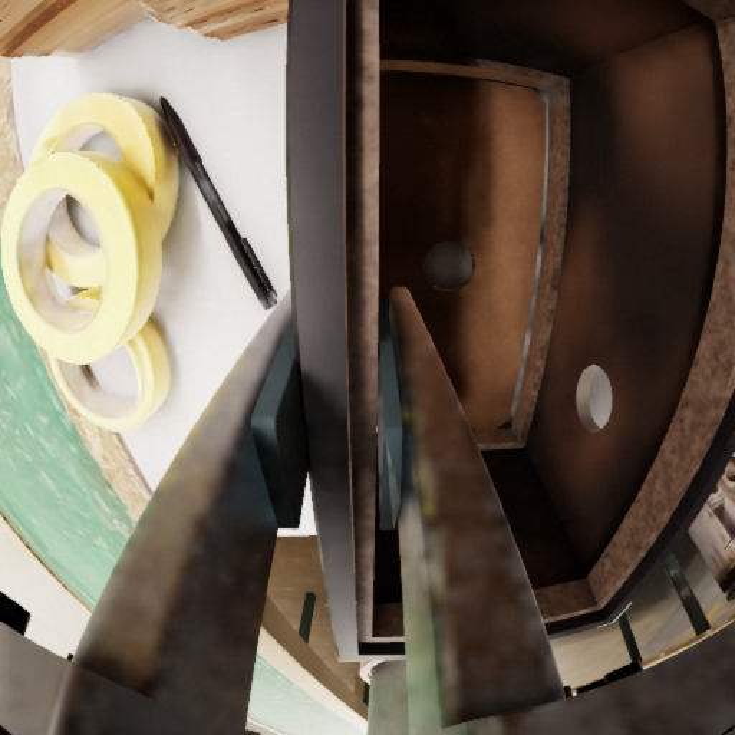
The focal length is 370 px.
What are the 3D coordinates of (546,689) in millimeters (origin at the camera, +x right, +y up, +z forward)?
(11, -20, 15)

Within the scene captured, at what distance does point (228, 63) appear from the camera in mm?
138

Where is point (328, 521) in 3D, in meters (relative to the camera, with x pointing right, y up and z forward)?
(-0.007, -0.029, 0.066)

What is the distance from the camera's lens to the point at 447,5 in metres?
0.073

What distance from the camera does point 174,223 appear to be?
178 millimetres

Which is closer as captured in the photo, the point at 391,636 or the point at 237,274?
the point at 391,636

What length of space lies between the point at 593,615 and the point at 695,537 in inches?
72.90

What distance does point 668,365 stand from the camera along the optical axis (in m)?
0.087

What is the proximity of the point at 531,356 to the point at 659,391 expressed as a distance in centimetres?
9.3

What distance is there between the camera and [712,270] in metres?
0.065

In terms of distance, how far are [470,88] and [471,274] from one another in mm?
96

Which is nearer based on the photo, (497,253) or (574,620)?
(574,620)

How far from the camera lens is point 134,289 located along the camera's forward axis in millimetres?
145

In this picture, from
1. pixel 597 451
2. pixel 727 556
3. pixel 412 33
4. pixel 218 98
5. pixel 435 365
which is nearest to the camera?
pixel 435 365

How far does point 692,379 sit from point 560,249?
0.321 ft

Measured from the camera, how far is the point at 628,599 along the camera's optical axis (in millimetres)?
91

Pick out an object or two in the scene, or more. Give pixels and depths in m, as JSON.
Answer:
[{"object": "yellow tape roll", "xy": [30, 277], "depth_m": 0.151}, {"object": "black pen", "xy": [178, 131], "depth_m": 0.147}]

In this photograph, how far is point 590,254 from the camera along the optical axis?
128mm
